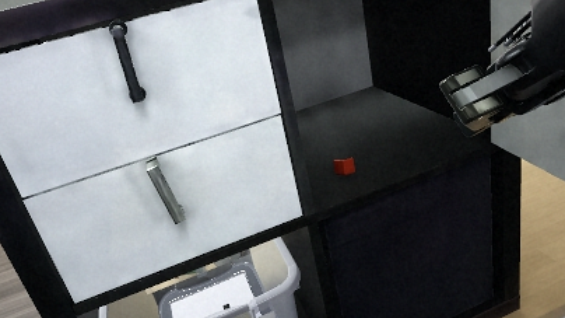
Give an estimate of the overall length of the white drawer @ column 195, row 184. Tell me briefly. That's around 12.9 inches.
So how far away from us is the white drawer @ column 195, row 184 in this picture? Tell me briefly. Somewhere near 20.4 inches.
